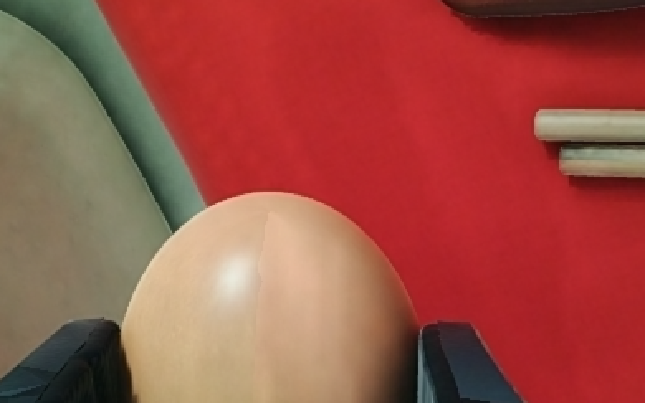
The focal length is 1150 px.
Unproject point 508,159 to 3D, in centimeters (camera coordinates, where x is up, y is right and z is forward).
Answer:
(0.9, 4.1, 25.4)

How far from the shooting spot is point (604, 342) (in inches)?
10.59

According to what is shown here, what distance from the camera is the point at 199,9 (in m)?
0.24

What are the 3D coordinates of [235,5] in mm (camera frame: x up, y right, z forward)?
(41, -18, 243)

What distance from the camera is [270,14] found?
9.61 inches

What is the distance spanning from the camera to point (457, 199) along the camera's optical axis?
0.845 ft

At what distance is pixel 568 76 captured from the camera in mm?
243

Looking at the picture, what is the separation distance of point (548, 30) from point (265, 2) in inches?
2.35

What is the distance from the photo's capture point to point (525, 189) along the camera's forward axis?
25.6cm

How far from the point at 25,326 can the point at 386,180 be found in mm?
83

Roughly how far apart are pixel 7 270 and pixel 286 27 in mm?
77

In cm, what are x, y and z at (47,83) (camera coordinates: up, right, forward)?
(2.8, -6.4, 27.4)

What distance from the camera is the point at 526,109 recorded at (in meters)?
0.25

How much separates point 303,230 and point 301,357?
0.049 feet

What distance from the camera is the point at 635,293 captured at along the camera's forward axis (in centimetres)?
26.1

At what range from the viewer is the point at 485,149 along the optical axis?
0.833 feet

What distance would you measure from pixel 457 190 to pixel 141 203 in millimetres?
82
